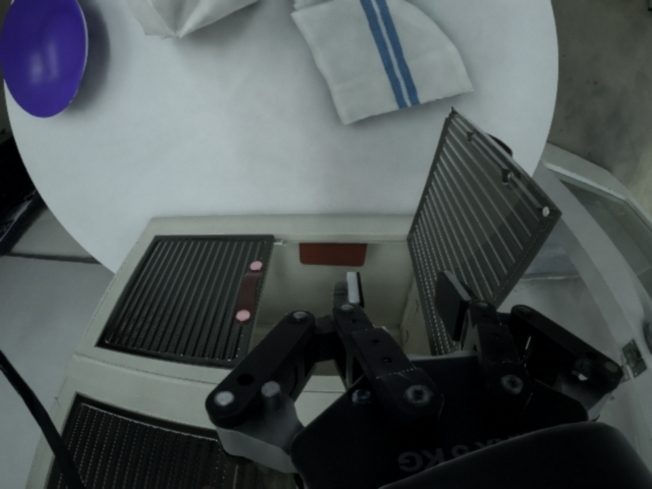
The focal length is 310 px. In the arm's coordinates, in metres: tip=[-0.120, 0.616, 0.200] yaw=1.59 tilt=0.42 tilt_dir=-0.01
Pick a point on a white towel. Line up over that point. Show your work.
White towel: at (367, 60)
Spot straight below the gripper: (363, 125)
Gap right in the image ~ 0.000 m
Gap up in the image ~ 0.086 m
Image right, in the arm's axes = (cos(yaw), sin(yaw)) = (cos(1.59), sin(1.59)) = (-0.019, 1.000)
Image up, in the arm's axes = (-sin(yaw), cos(yaw)) = (-1.000, -0.019)
Move = gap right * image right + gap up * image up = 0.000 * (-0.019, 1.000) + 0.086 * (-1.000, -0.019) = (-0.086, -0.002) m
Goal = tip + move = (-0.120, 0.616) + (-0.086, -0.002) = (-0.206, 0.614) m
Length of the move = sqrt((-0.086)**2 + (-0.002)**2) = 0.086 m
Lined up before moving (within 0.02 m)? 0.086 >= 0.02, so no
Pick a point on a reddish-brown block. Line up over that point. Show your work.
Reddish-brown block: at (344, 256)
Spot straight below the gripper: (363, 125)
Gap right in the image ~ -0.023 m
Gap up in the image ~ -0.183 m
Image right, in the arm's axes = (cos(yaw), sin(yaw)) = (cos(1.59), sin(1.59)) = (-0.019, 1.000)
Image up, in the arm's axes = (-sin(yaw), cos(yaw)) = (-1.000, -0.019)
Move = gap right * image right + gap up * image up = -0.023 * (-0.019, 1.000) + (-0.183) * (-1.000, -0.019) = (0.183, -0.020) m
Goal = tip + move = (-0.120, 0.616) + (0.183, -0.020) = (0.063, 0.596) m
Length of the move = sqrt(0.183**2 + (-0.020)**2) = 0.184 m
Lined up before moving (within 0.02 m)? 0.184 >= 0.02, so no
